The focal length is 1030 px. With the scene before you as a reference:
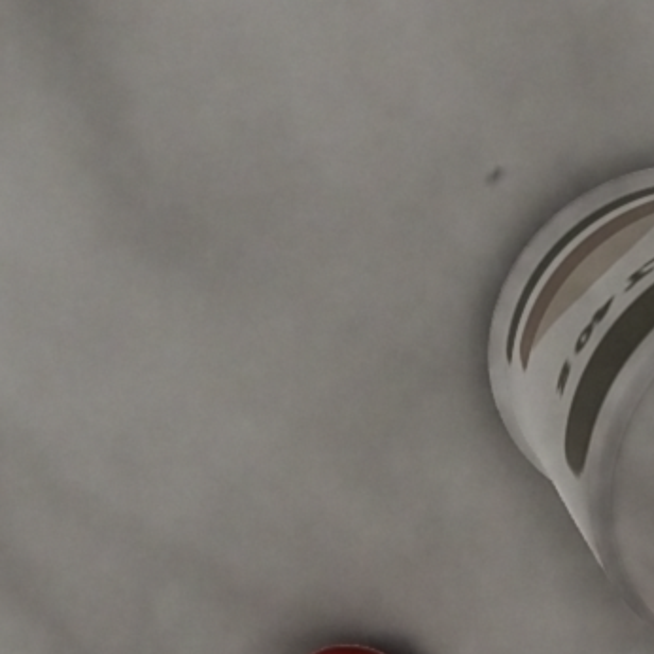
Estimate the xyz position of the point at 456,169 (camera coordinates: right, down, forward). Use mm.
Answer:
(15, -18, 124)

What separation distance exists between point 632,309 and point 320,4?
2.08 inches

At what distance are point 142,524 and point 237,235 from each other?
0.133 feet

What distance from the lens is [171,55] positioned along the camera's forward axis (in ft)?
0.399

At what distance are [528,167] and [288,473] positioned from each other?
4.8 cm

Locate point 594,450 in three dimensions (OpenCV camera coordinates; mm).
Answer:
(22, 10, 86)

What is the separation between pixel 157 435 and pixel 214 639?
31 millimetres

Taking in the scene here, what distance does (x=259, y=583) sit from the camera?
0.137 metres

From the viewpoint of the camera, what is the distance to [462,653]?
0.459ft

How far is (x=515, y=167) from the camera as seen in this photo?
12.4 centimetres

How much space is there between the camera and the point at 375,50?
12.1cm

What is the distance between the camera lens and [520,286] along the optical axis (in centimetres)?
12.3

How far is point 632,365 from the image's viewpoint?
3.32 inches

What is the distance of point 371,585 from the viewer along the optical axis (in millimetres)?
137

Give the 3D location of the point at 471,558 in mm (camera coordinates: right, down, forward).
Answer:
(19, 31, 137)

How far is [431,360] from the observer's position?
0.130 metres
